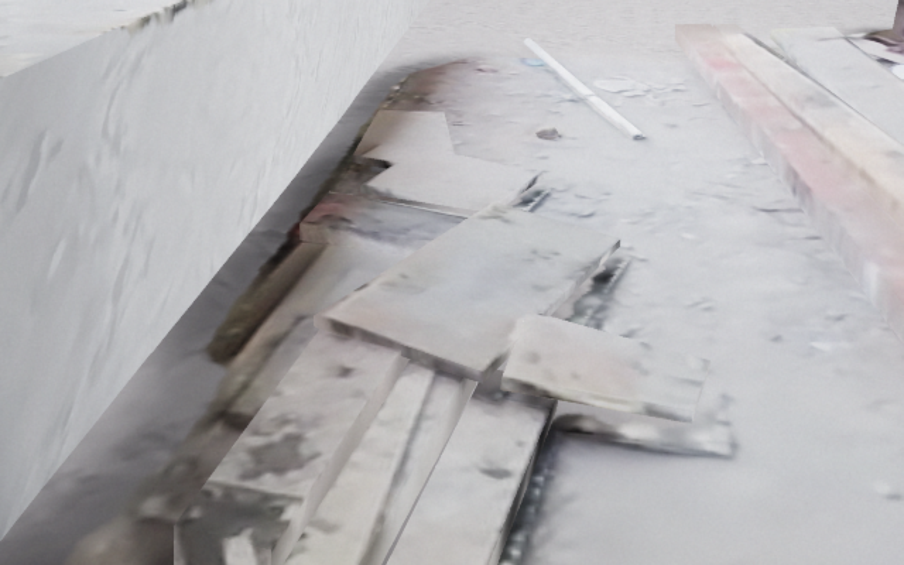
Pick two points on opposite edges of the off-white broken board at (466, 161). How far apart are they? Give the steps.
Real span: about 28.9 cm
Opposite edges: (357, 145), (543, 173)
Span in pixels = sqrt((543 - 357)^2 + (173 - 145)^2) = 188 px
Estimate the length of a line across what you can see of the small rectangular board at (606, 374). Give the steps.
Real span: about 16.6 cm
Opposite edges: (512, 349), (699, 400)
Span in pixels = sqrt((699 - 512)^2 + (400 - 349)^2) = 194 px
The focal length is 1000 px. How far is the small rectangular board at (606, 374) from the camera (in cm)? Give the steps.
Depth = focal length * real span / span in pixels = 1000 * 16.6 / 194 = 85.6 cm
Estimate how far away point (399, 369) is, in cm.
87.7
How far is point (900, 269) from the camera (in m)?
1.12
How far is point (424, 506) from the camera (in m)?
0.71
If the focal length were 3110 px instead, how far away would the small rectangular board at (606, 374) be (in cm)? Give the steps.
Depth = focal length * real span / span in pixels = 3110 * 16.6 / 194 = 266.1 cm
